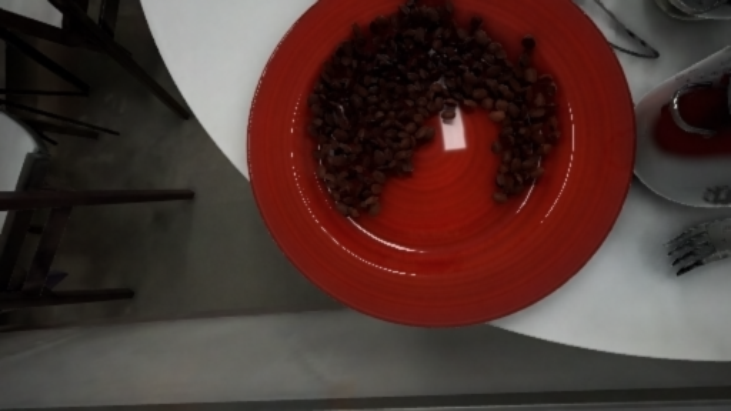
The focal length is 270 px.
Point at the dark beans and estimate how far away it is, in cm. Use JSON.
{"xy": [439, 103], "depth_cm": 19.5}
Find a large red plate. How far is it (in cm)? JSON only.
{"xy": [430, 223], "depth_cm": 19.6}
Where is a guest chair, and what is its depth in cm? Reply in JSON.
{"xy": [52, 13], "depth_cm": 71.0}
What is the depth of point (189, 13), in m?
0.24
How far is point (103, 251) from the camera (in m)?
1.03
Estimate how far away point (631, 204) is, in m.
0.18
